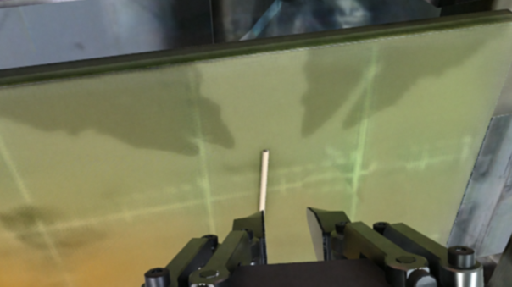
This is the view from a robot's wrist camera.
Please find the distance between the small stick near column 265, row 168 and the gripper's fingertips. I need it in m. Close to 0.056 m.
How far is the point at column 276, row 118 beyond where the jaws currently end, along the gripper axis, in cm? 4.0 cm in the pointing direction.
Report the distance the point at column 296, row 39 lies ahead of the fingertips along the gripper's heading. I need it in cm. 2.7 cm along the approach axis.
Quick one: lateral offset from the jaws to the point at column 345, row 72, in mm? Just about 35 mm to the right.
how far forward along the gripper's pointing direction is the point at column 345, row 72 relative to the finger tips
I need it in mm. 33 mm or so.
